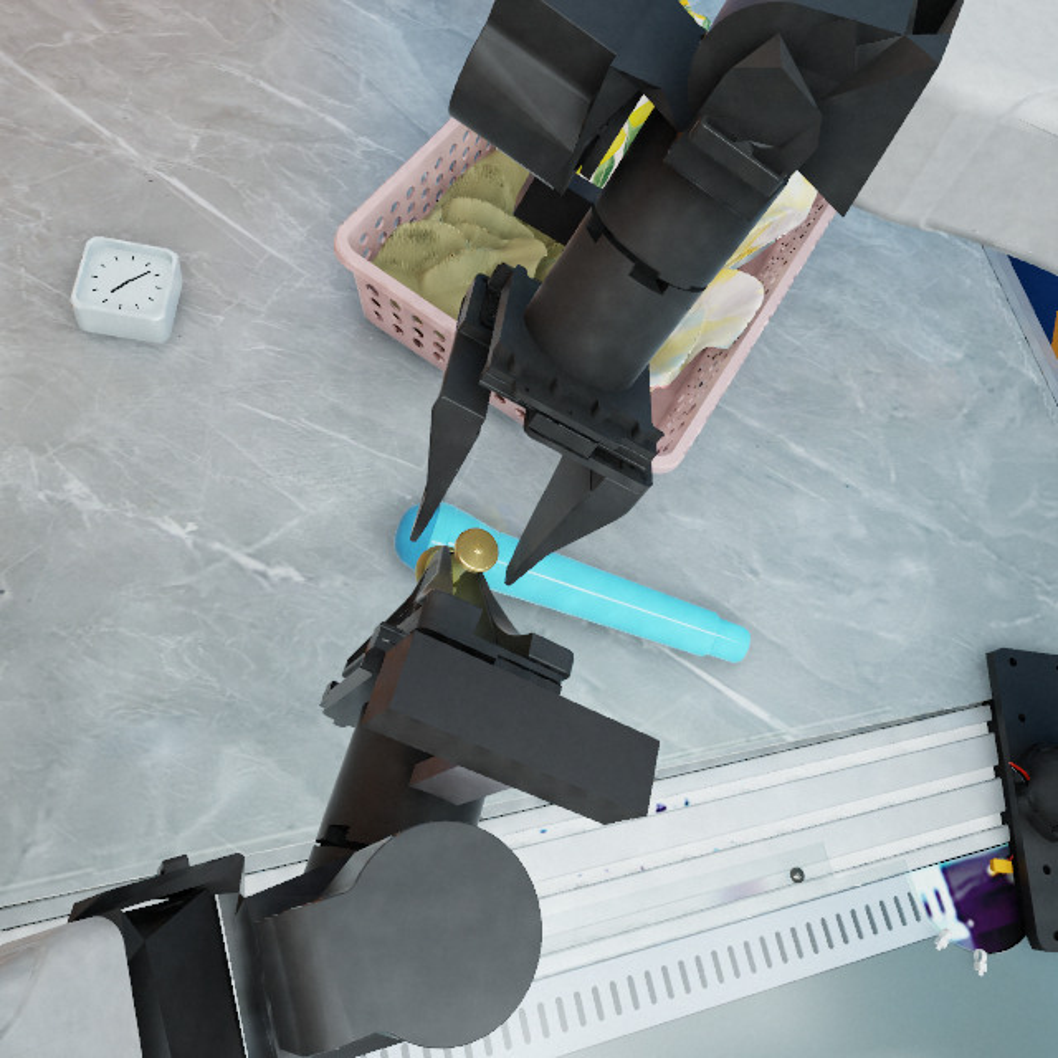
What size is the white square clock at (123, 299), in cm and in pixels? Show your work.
Actual span ≈ 6.2 cm
Edge pixels: (117, 337), (134, 243)
Span in pixels = √((134 - 117)² + (337 - 243)²) = 96 px
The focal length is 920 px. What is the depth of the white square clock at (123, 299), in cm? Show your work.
Depth = focal length · actual span / span in pixels = 920 · 6.2 / 96 = 59.4 cm
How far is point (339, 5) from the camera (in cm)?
75.8
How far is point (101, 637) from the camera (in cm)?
52.5
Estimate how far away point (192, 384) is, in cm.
59.8
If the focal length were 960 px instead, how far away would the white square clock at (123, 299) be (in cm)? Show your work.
Depth = focal length · actual span / span in pixels = 960 · 6.2 / 96 = 62.0 cm
